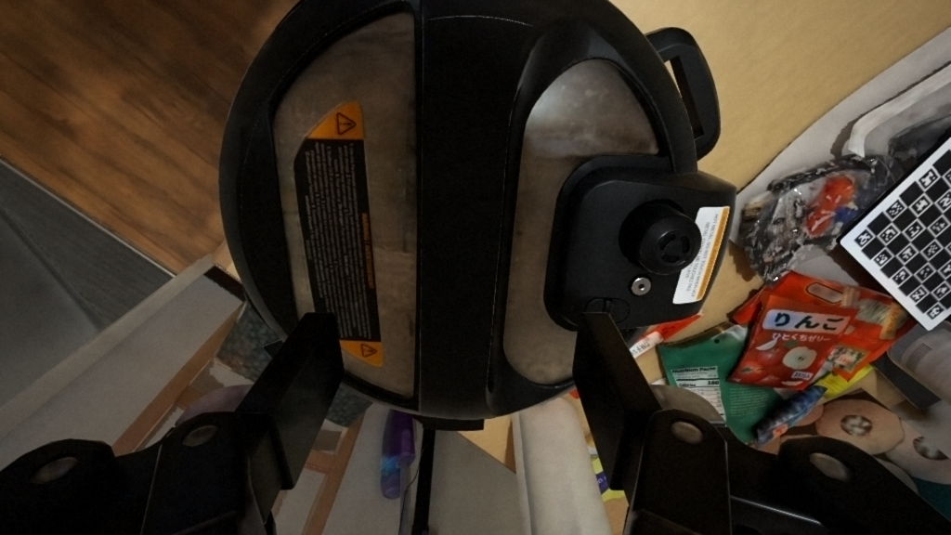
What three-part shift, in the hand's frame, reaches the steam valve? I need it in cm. right: 8.2 cm, up: 0.8 cm and forward: 6.6 cm
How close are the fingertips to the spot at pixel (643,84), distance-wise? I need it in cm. 14.4 cm
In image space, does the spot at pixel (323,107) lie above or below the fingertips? above
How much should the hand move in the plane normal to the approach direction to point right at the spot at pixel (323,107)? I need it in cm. left: 6.4 cm and up: 5.6 cm
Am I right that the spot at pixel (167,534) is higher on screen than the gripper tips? no
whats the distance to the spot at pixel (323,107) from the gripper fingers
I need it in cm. 12.9 cm
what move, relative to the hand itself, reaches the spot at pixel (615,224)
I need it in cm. right: 7.0 cm, up: 0.5 cm and forward: 8.4 cm
